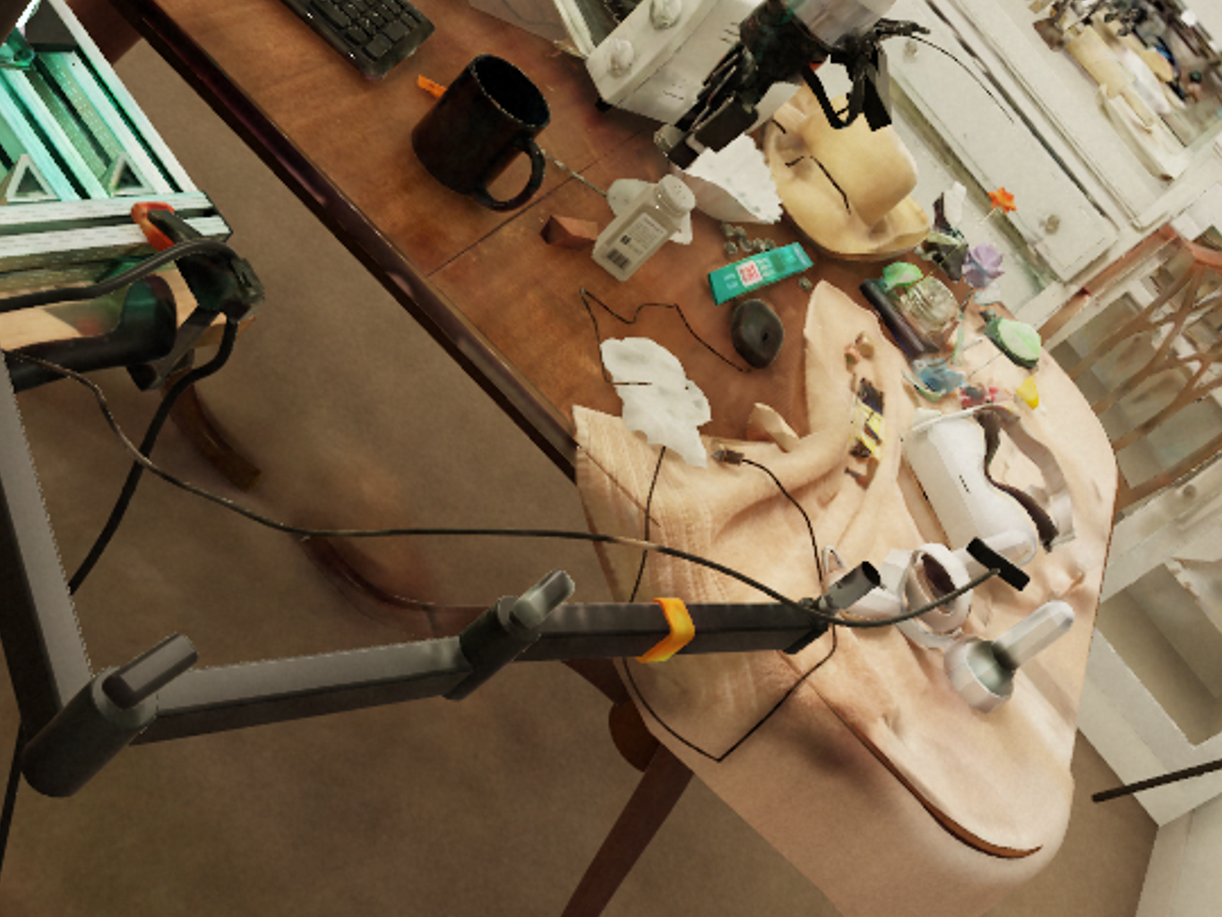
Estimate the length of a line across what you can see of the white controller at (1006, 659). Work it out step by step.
Actual size ≈ 12.3 cm
Opposite edges: (955, 685), (1069, 628)
Size in the image = √((1069 - 955)² + (685 - 628)²) = 127 px
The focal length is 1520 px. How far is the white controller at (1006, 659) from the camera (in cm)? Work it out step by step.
Depth = focal length × actual size / size in the image = 1520 × 12.3 / 127 = 147.2 cm
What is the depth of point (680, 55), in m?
1.585
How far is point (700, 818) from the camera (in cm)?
229.4
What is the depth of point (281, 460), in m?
2.101
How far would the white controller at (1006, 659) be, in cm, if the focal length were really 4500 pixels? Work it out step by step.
Depth = focal length × actual size / size in the image = 4500 × 12.3 / 127 = 435.8 cm
